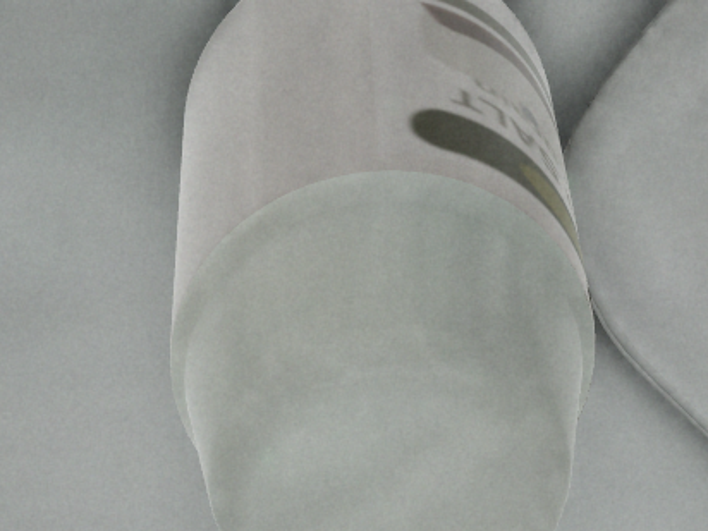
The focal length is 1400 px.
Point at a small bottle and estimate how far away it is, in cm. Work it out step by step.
Location: (279, 61)
Endpoints: (180, 175), (563, 161)
Size in pixels = sqrt((563 - 180)^2 + (175 - 161)^2) = 383 px
Physical size: about 3.7 cm
Depth = focal length * physical size / size in pixels = 1400 * 3.7 / 383 = 13.5 cm
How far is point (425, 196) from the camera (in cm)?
11.2
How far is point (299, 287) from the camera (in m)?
0.107
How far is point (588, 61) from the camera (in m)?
0.161
